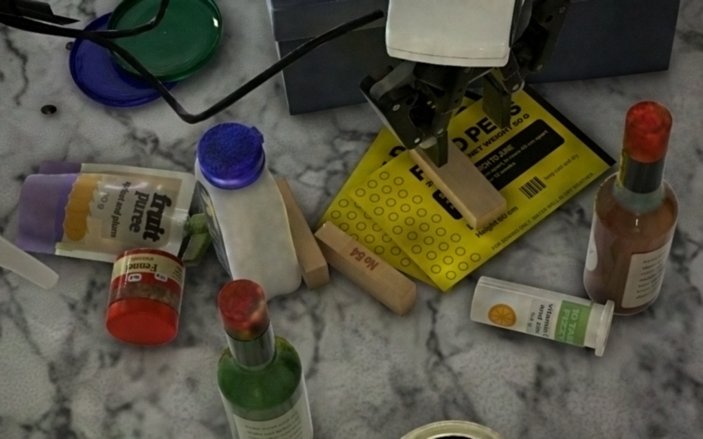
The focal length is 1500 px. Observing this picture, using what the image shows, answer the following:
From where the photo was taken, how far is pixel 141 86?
1.08m

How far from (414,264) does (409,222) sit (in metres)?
0.03

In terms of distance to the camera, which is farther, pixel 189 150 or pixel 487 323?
pixel 189 150

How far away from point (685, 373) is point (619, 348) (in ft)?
0.14

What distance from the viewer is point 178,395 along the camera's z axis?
94.7 cm

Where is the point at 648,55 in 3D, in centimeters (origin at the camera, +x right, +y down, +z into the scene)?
(20.7, -11.4, 104.4)

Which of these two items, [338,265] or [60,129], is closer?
[338,265]

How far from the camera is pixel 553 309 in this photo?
92.9cm

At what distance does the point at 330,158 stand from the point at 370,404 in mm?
189

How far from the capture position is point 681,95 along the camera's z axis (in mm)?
1051

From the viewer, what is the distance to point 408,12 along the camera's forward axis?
2.490 feet

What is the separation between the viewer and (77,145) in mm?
1056

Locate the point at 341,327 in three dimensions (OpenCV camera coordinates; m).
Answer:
(-0.006, 0.070, 0.967)

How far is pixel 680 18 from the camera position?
108.7 centimetres

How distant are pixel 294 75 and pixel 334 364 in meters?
0.20

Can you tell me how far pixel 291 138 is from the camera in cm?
104.9
